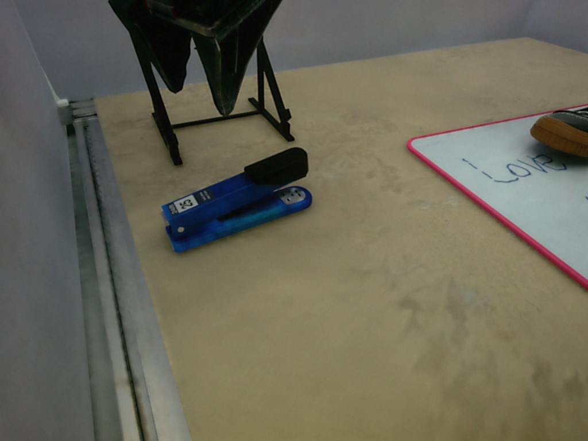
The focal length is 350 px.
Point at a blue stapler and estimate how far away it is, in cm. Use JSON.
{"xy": [251, 188], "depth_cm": 32.3}
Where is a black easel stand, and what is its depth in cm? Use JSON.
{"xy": [144, 65], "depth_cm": 42.1}
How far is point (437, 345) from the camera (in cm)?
25.9
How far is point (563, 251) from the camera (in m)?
0.331
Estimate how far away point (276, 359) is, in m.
0.247
